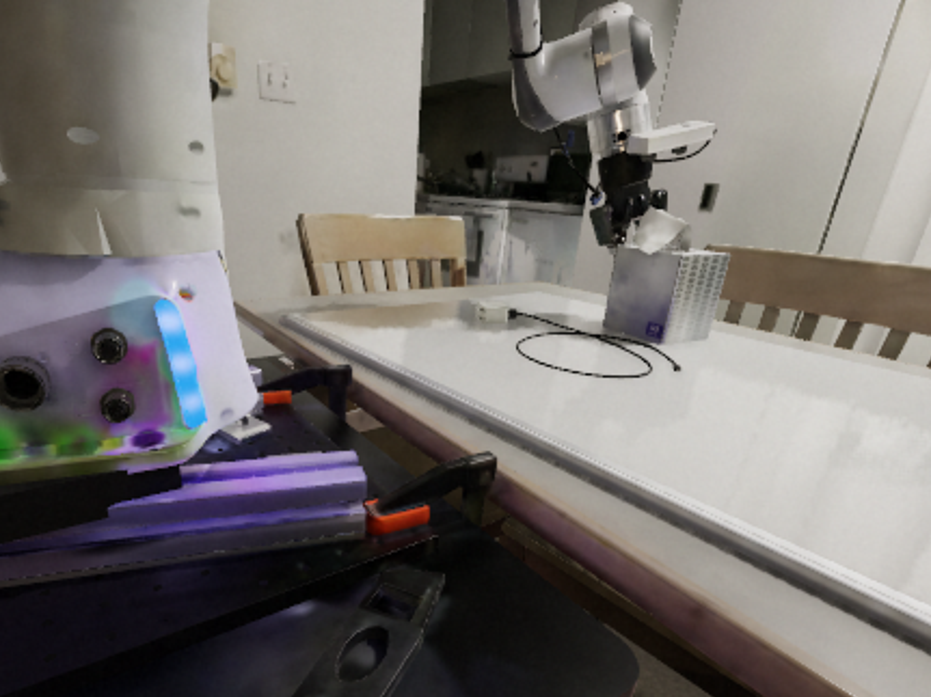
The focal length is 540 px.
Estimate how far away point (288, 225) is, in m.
1.779
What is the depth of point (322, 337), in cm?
70.6
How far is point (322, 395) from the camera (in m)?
0.949
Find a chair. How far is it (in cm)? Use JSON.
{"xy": [869, 290], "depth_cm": 88.4}
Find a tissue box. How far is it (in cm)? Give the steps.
Location: (655, 281)
Edges: (609, 284), (716, 303)
Size in the image = sqrt((716 - 609)^2 + (303 - 284)^2) = 109 px
True size: about 15.7 cm
Distance = focal length * true size / size in the image = 540 * 15.7 / 109 = 77.8 cm
